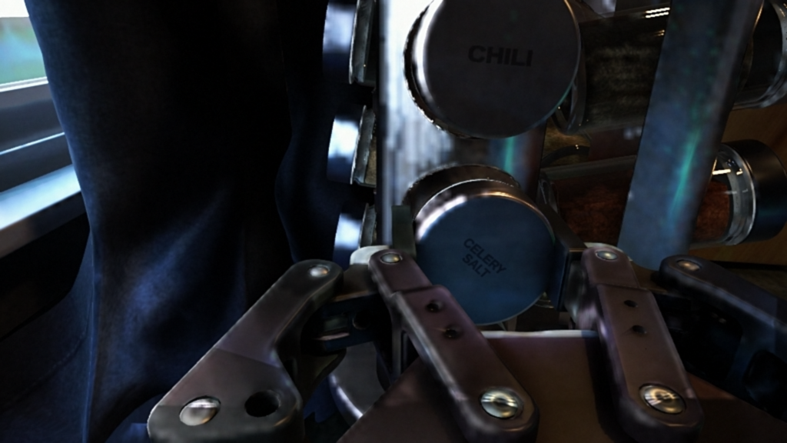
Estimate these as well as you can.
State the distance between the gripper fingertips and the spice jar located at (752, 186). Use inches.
4.4 in
